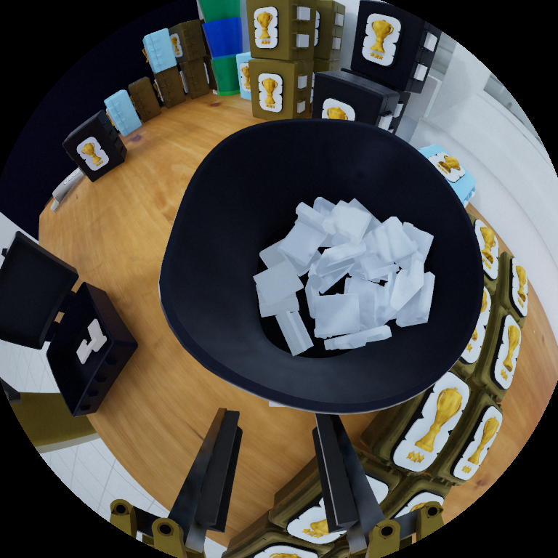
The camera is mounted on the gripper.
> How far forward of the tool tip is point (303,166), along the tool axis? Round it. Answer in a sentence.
That'd be 1 centimetre.
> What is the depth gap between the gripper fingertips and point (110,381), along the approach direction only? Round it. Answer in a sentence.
Point (110,381) is 4 centimetres ahead.
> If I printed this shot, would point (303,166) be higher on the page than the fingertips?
Yes.
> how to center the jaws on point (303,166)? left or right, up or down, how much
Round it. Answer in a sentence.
Move 1 centimetre to the right and 14 centimetres up to align with point (303,166).
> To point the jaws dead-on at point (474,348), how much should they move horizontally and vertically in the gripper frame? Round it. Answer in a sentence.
Translate 16 centimetres to the right and 2 centimetres up.
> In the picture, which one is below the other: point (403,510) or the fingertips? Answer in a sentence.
Point (403,510) appears below the fingertips in the picture.
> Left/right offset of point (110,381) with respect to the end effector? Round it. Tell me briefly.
For point (110,381): 17 centimetres to the left.
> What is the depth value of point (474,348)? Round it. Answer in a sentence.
The camera is 11 centimetres from point (474,348).
